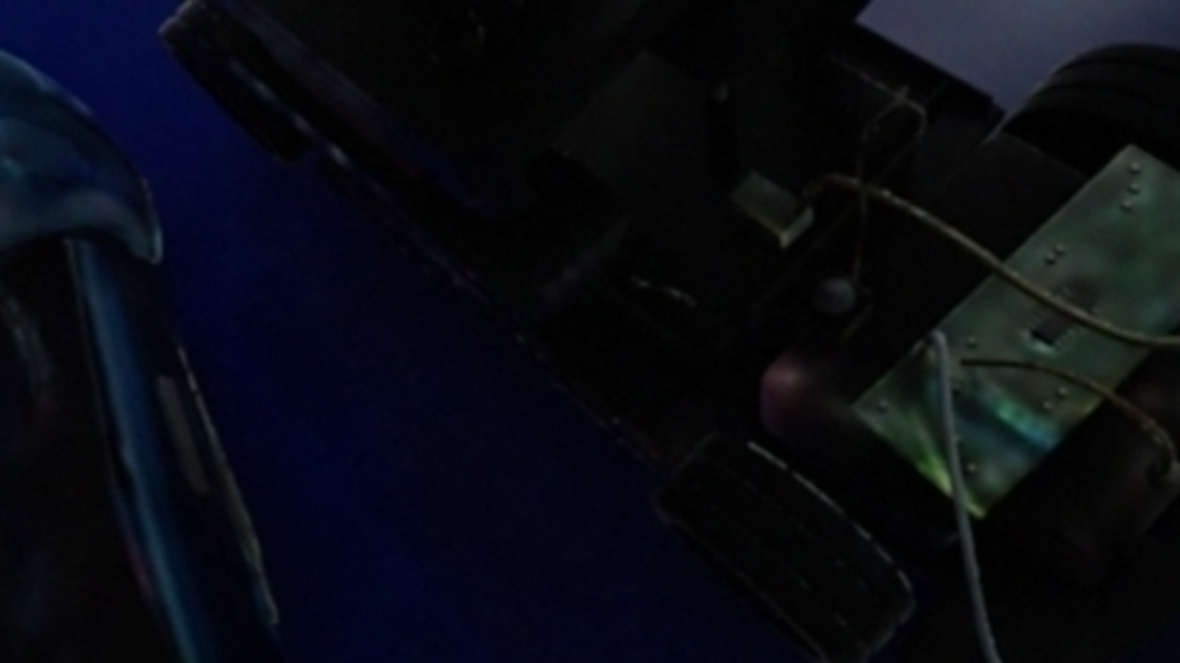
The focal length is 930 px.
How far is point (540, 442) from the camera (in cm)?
23.2
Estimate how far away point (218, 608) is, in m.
0.18
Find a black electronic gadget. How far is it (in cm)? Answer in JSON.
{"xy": [1012, 276], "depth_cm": 12.3}
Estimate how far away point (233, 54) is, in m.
0.14
